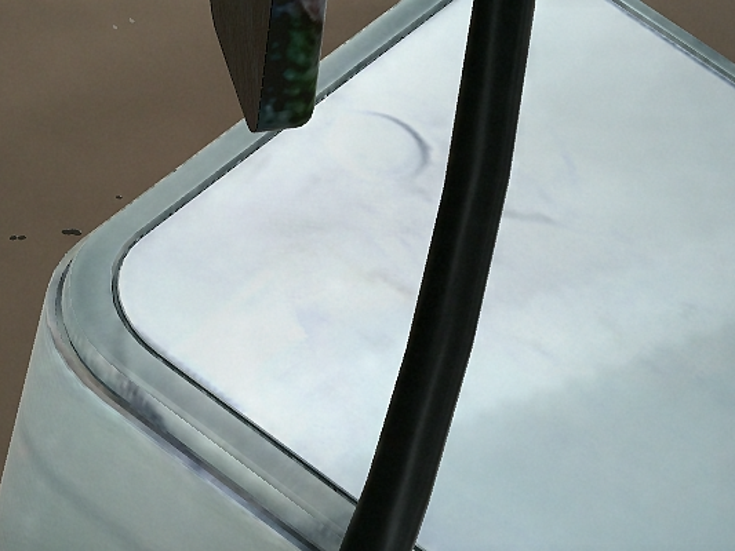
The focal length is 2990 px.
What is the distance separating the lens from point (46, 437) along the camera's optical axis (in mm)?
471

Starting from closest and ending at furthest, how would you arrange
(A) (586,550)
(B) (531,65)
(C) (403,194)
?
(A) (586,550)
(C) (403,194)
(B) (531,65)

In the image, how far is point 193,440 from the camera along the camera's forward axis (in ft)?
1.48

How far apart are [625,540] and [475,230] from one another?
0.22 metres

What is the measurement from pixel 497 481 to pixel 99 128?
234 mm

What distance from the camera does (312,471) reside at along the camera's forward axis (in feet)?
1.47

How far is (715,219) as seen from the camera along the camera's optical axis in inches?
20.10

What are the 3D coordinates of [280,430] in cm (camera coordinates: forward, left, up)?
(45.1, 1.3, -2.3)

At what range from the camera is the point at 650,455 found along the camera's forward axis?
468 millimetres

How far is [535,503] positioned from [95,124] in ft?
0.79

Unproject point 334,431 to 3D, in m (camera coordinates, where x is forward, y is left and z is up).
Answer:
(0.454, 0.005, -0.024)

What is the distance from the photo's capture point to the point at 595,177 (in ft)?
1.67

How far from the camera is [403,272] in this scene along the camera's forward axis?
482 mm

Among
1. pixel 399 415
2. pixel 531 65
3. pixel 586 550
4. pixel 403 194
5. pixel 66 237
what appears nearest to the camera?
pixel 399 415

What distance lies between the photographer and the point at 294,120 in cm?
31.8

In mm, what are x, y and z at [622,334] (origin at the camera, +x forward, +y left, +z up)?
(485, -41, -10)

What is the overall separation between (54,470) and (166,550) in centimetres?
2.3

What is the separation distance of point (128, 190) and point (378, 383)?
0.20m

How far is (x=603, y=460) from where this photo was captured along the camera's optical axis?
465 millimetres

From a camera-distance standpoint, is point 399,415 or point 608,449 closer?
point 399,415

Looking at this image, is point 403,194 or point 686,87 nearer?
point 403,194

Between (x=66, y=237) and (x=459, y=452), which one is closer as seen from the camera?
(x=459, y=452)

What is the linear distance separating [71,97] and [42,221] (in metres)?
0.04
